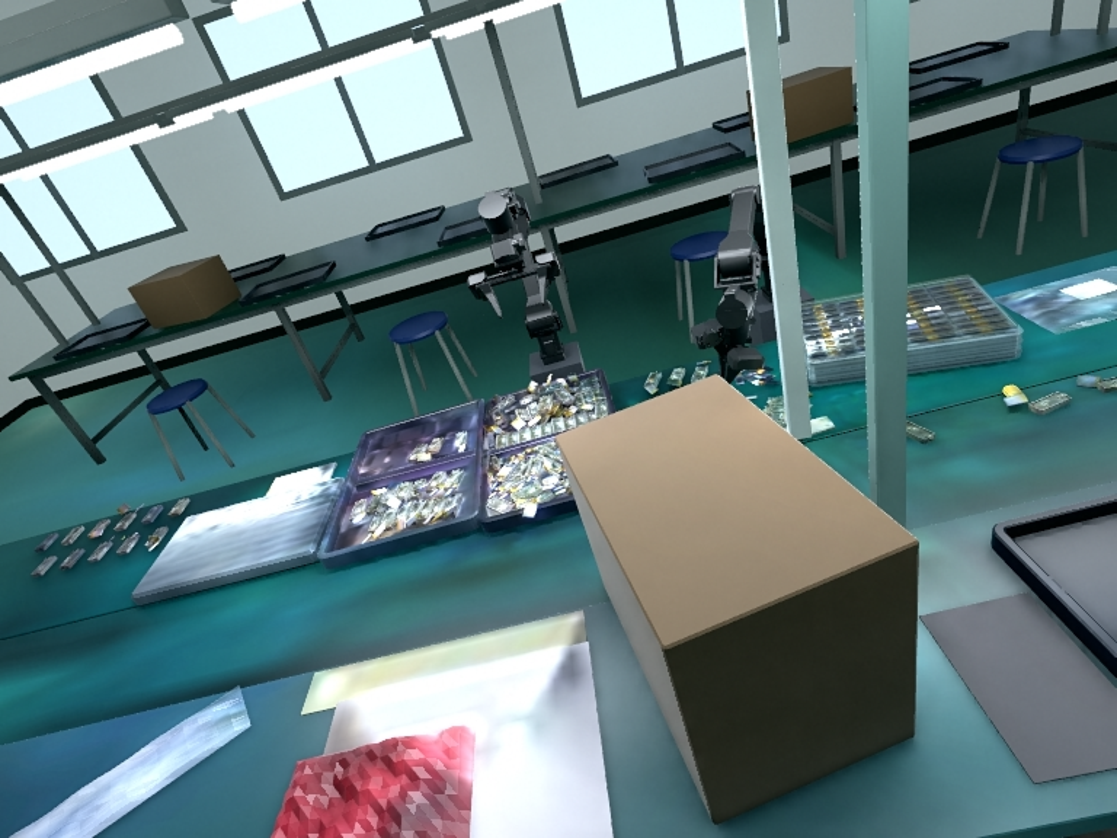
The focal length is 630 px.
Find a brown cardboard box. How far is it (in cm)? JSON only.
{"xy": [780, 701], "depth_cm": 58.4}
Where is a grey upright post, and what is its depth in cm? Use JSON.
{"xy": [787, 326], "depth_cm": 102.7}
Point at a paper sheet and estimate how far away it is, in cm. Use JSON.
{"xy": [1014, 649], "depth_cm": 71.8}
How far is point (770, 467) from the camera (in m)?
0.66
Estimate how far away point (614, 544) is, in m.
0.63
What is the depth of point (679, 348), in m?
3.00
